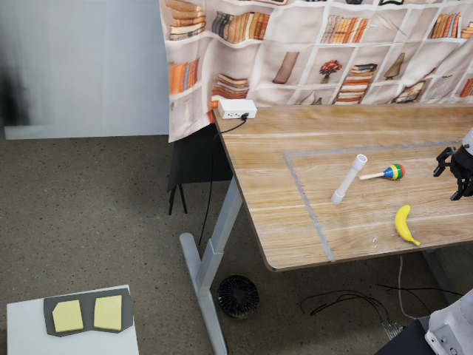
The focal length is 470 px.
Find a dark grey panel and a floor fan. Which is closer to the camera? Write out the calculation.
Dark grey panel: at (78, 308), depth ≈ 174.7 cm
Floor fan: at (239, 307), depth ≈ 221.9 cm
Comparison: 174.7 < 221.9
Closer: dark grey panel
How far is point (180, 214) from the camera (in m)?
2.562
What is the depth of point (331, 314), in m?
2.374
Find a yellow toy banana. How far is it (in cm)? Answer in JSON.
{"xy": [400, 220], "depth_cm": 164.1}
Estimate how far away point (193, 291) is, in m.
2.278
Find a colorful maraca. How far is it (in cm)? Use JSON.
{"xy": [396, 172], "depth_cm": 178.4}
